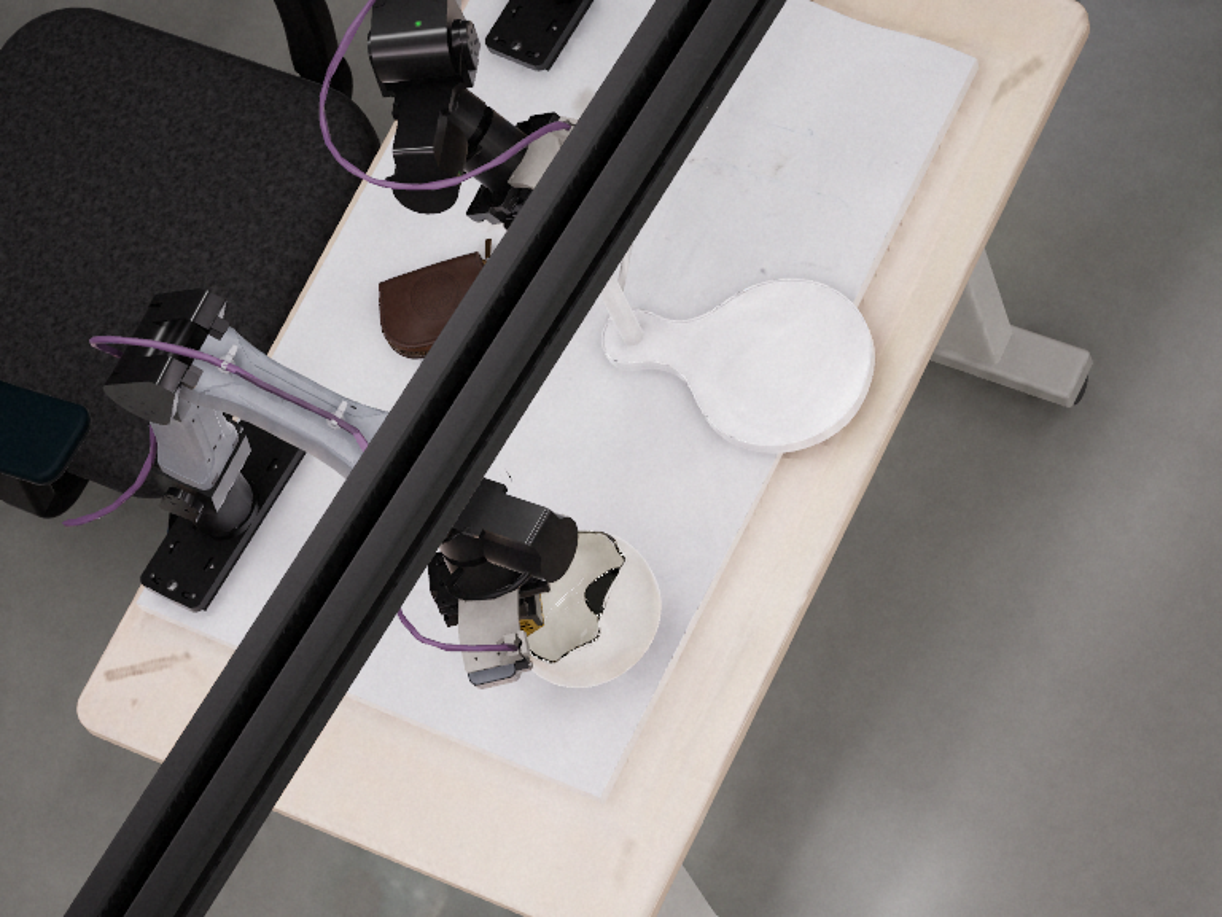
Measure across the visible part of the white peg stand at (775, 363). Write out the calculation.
Actual size ≈ 26.0 cm
Edge pixels: (603, 329), (870, 383)
Apparent size = √((870 - 603)² + (383 - 329)²) = 272 px
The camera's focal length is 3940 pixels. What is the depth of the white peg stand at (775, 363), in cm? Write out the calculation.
Distance from the camera = focal length · actual size / apparent size = 3940 · 26.0 / 272 = 376.6 cm
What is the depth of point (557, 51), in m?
3.775
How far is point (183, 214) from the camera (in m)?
4.048
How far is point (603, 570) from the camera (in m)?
3.465
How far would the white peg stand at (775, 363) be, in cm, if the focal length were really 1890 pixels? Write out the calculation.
Distance from the camera = focal length · actual size / apparent size = 1890 · 26.0 / 272 = 180.7 cm
